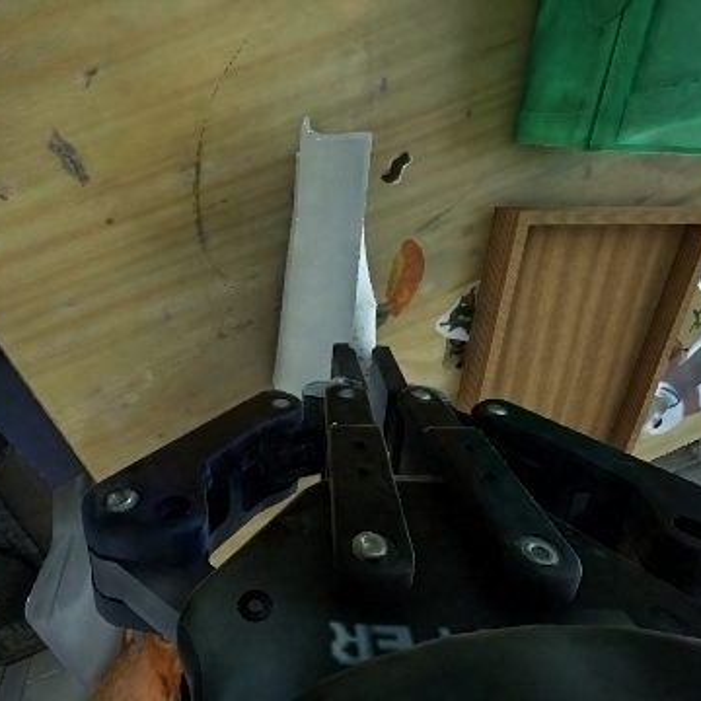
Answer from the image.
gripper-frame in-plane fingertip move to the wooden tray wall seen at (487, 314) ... 10.7 cm right / 2.6 cm down
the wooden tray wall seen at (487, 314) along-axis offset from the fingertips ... 14.7 cm
